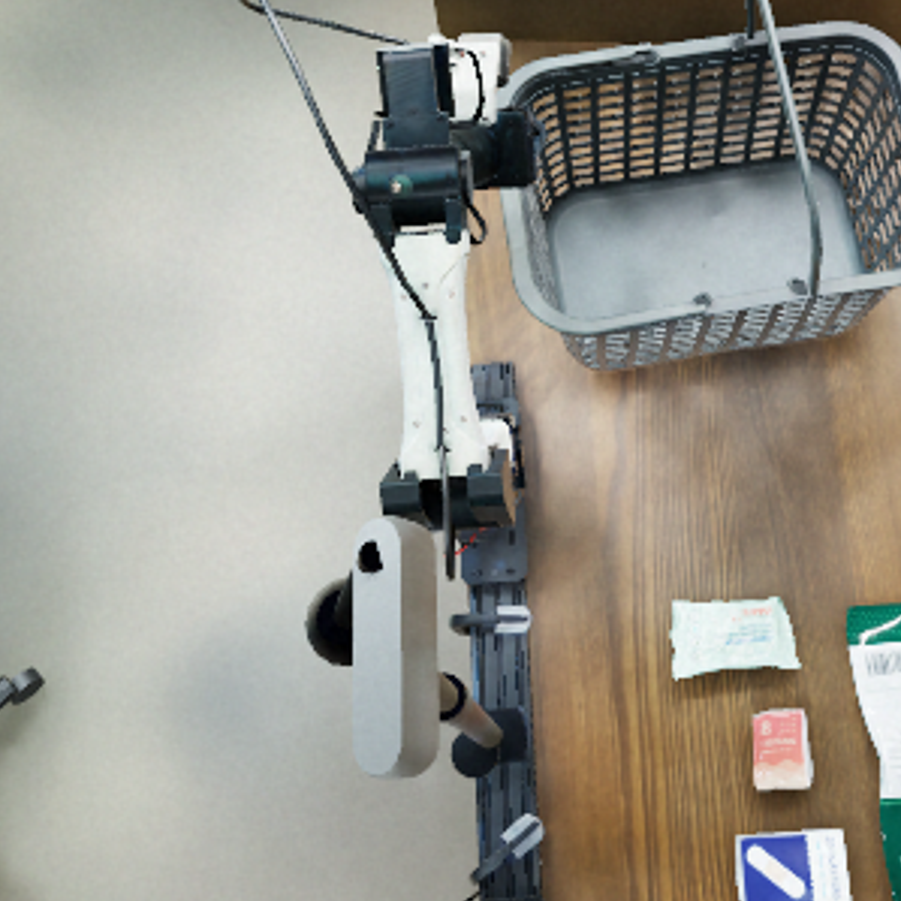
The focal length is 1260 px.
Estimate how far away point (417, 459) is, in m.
0.921
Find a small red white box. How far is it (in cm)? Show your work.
Pixel: (787, 754)
Endpoints: (783, 711), (783, 788)
Span in the image = 788 − 711 = 77 px
Physical span ≈ 7.3 cm
Distance from the camera = focal length × physical span ÷ span in the image = 1260 × 7.3 ÷ 77 = 119.5 cm
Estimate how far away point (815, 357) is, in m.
1.457
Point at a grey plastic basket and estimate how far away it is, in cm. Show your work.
Pixel: (691, 257)
Endpoints: (672, 42), (764, 346)
Span in the image = √((764 − 672)² + (346 − 42)²) = 318 px
Physical span ≈ 33.9 cm
Distance from the camera = focal length × physical span ÷ span in the image = 1260 × 33.9 ÷ 318 = 134.3 cm
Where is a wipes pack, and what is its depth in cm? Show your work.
Pixel: (700, 649)
Endpoints: (672, 640), (792, 633)
Span in the image = √((792 − 672)² + (640 − 633)²) = 120 px
Physical span ≈ 12.6 cm
Distance from the camera = focal length × physical span ÷ span in the image = 1260 × 12.6 ÷ 120 = 132.3 cm
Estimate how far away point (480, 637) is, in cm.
132.8
